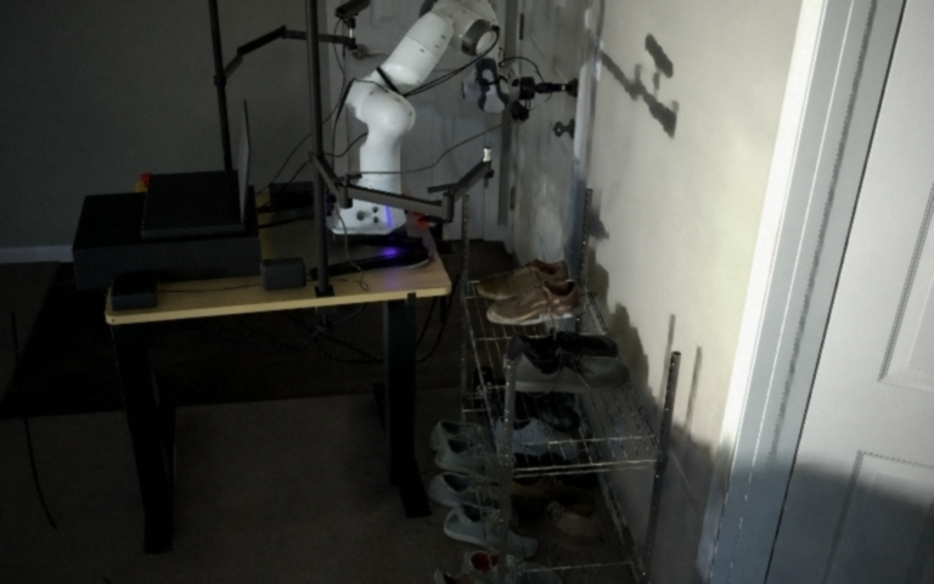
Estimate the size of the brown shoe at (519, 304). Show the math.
Real size ≈ 27.8 cm
Endpoints: (487, 310), (579, 294)
Size in pixels = √((579 − 487)² + (310 − 294)²) = 93 px
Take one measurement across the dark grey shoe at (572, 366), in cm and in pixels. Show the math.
Real size ≈ 10.5 cm
Endpoints: (572, 352), (573, 392)
Size in pixels = √((573 − 572)² + (392 − 352)²) = 40 px
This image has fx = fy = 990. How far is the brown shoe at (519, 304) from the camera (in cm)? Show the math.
Depth = focal length × real size / size in pixels = 990 × 27.8 / 93 = 295.9 cm
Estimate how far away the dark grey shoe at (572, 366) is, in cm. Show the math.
Depth = focal length × real size / size in pixels = 990 × 10.5 / 40 = 259.9 cm
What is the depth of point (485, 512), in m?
2.972
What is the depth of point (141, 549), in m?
2.897
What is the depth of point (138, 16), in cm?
392.1
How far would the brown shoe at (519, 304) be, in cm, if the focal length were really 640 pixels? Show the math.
Depth = focal length × real size / size in pixels = 640 × 27.8 / 93 = 191.3 cm
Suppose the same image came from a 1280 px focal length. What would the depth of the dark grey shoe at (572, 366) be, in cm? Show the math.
Depth = focal length × real size / size in pixels = 1280 × 10.5 / 40 = 336.0 cm
